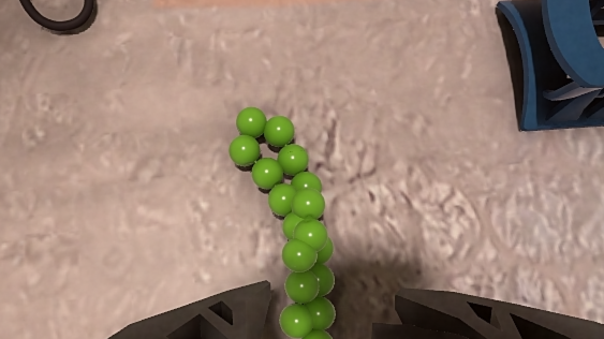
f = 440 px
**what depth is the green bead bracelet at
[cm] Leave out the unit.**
11.9

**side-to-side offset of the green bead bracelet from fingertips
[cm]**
left: 0.2

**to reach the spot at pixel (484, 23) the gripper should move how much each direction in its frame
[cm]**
right: 6.4, up: 7.1, forward: 7.9

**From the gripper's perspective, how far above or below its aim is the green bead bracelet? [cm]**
up: 0.7

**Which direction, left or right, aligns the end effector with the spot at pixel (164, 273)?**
left

